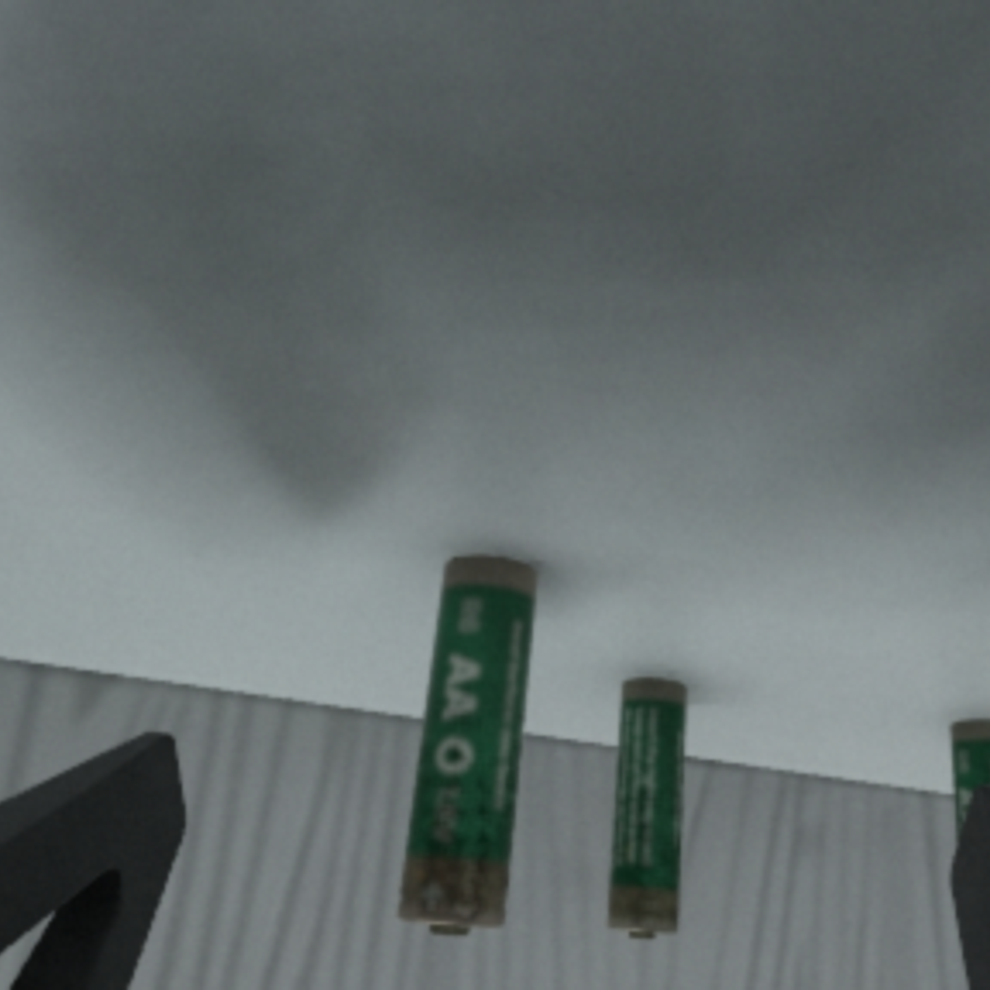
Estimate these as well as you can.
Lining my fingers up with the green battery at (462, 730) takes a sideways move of 0.6 inches left.
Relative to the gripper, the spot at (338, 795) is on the left.
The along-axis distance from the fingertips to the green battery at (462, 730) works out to 0.7 inches.
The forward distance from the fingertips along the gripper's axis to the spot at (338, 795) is 4.8 inches.
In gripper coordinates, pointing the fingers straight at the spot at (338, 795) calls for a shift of 2.8 inches left and 4.5 inches down.
